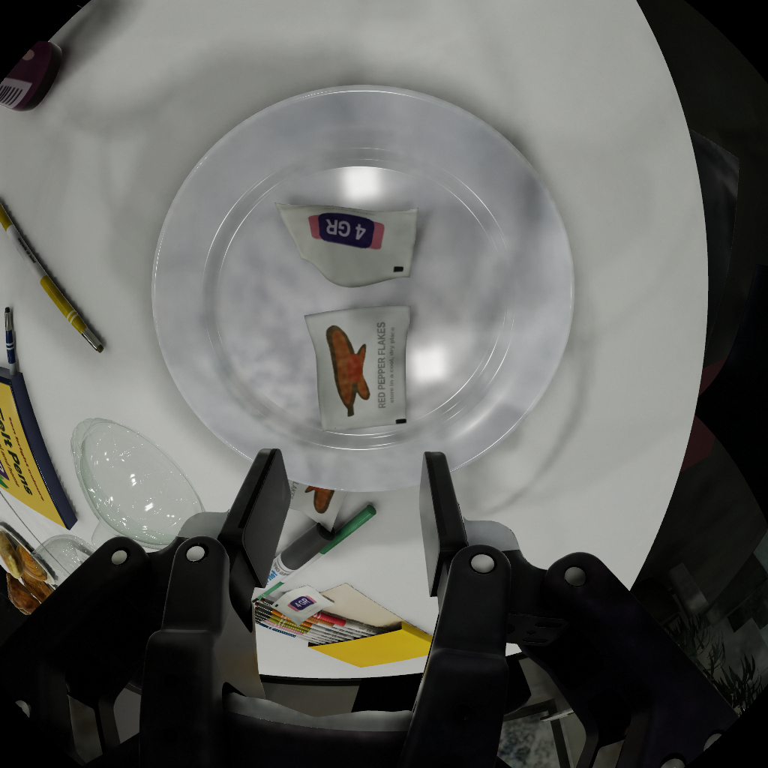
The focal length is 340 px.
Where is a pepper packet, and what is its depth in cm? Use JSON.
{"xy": [357, 395], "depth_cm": 15.2}
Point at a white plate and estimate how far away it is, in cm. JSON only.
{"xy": [502, 250], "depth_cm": 12.3}
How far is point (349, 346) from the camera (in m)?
0.14
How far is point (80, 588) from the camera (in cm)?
3.9
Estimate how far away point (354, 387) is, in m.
0.15
